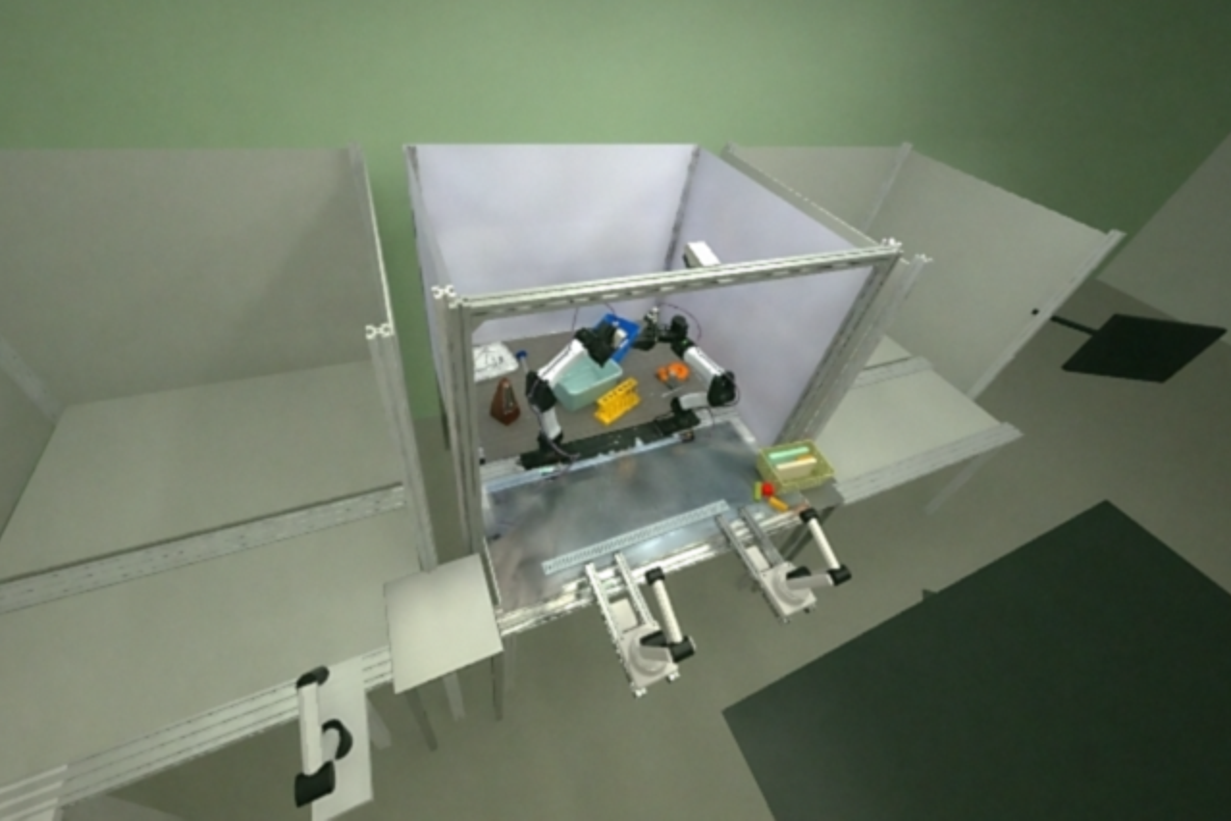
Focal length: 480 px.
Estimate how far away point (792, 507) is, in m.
1.874
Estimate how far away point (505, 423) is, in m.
1.986
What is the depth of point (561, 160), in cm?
196.2
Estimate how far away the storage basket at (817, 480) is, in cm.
202.9
